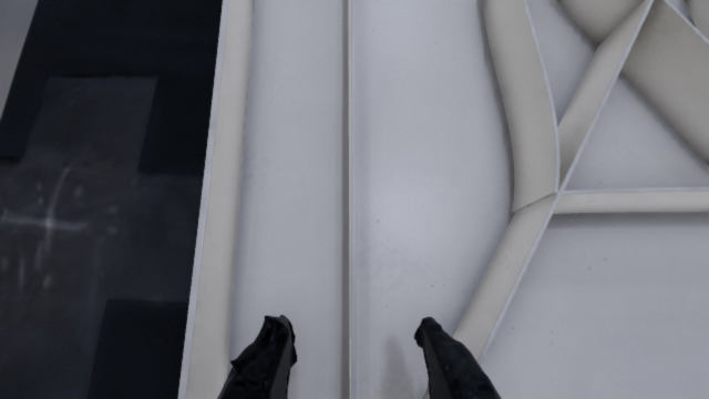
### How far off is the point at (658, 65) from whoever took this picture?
about 16.6 cm

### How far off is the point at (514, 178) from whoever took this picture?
about 16.9 cm

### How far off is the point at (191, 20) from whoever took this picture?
about 19.7 cm

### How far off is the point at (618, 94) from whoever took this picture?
about 18.0 cm

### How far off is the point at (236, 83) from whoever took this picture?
about 16.3 cm

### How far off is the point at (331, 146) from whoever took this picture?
about 17.4 cm

